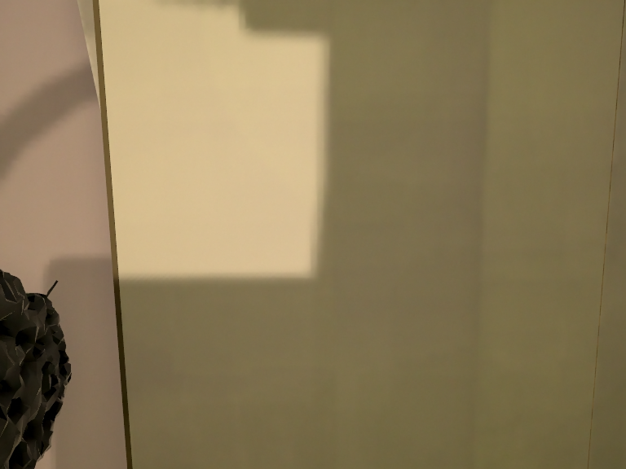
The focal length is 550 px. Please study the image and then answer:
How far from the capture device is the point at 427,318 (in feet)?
0.26

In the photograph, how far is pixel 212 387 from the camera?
0.255ft

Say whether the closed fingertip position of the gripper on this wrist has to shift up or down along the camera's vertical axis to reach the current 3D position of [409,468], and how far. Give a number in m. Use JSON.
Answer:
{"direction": "down", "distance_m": 0.020}

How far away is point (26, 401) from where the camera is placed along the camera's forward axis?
6.6cm

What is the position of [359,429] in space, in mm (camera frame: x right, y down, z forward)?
(7, 29, 81)

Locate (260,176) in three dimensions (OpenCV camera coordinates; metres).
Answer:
(-0.007, -0.008, 0.074)

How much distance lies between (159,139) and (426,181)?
0.118ft

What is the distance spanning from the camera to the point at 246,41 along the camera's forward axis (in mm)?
71

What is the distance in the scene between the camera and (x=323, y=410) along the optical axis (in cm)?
8.1

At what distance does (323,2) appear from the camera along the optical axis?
0.233 ft

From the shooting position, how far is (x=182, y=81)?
0.231ft

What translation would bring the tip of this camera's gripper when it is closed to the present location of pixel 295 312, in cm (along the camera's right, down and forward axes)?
(-1.4, -0.4, 0.3)

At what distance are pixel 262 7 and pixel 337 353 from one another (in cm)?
4.8

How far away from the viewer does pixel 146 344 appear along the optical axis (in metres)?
0.07

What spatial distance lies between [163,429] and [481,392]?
4.6 cm

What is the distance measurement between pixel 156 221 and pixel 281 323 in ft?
0.07

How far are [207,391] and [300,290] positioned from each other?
0.02 m

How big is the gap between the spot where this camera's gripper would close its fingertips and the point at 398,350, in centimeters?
0.5

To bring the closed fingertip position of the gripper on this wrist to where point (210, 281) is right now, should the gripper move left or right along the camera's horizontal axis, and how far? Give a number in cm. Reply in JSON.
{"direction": "left", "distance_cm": 2.5}

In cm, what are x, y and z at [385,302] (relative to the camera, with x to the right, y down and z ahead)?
(1.0, 1.0, 7.8)

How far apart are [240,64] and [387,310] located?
0.04 metres

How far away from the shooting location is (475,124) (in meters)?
0.07
